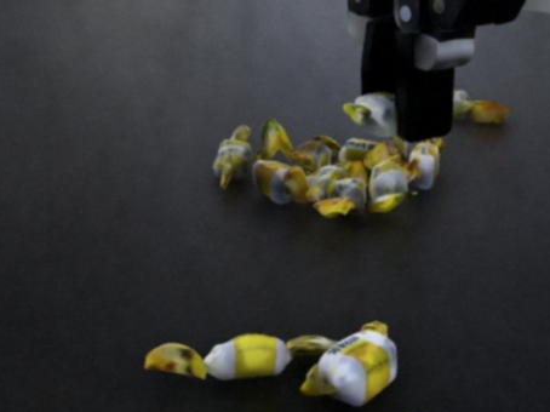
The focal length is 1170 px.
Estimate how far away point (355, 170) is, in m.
0.503
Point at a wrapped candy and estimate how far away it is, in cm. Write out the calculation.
Location: (377, 122)
Opposite edges: (370, 94), (370, 132)
Apparent size = 132 - 94 = 38 px
Actual size ~ 1.3 cm
Distance from the camera = focal length * actual size / apparent size = 1170 * 1.3 / 38 = 40.0 cm
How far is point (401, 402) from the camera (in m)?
0.341
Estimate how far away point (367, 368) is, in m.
0.334
